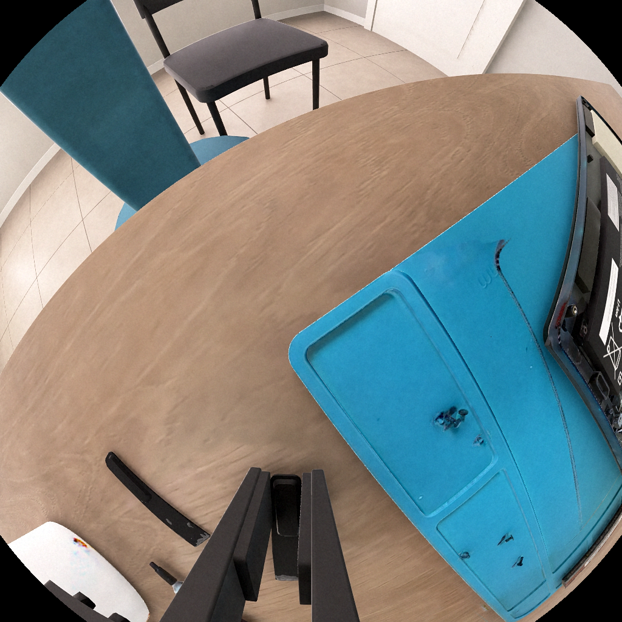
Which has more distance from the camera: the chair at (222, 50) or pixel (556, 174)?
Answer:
chair at (222, 50)
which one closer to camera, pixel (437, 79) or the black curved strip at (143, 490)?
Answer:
black curved strip at (143, 490)
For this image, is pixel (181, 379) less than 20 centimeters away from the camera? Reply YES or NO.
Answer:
YES
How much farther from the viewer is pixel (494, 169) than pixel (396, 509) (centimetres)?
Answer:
2.1
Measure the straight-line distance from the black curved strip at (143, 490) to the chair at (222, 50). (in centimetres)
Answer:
95.4
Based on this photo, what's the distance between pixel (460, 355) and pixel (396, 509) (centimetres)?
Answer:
7.0
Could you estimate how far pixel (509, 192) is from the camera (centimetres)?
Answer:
10.2
